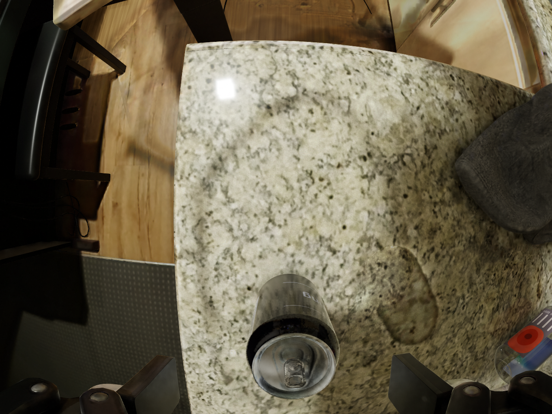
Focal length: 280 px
Operator: how far do the fingers have to go forward to get to the drink can
No need to be exact.
Robot: 2 inches
Operator: How should I move — left/right, up/down — so the gripper aims at the point at (x=188, y=122)? No need to be exact.
Robot: left 4 inches, up 7 inches
Operator: What lateral offset separates the point at (x=388, y=299) from the gripper's fingertips? No need to be exact.
Robot: right 5 inches
Operator: Determine the axial distance between the fingertips and the point at (x=388, y=299). No need to be exact.
Robot: 7 inches
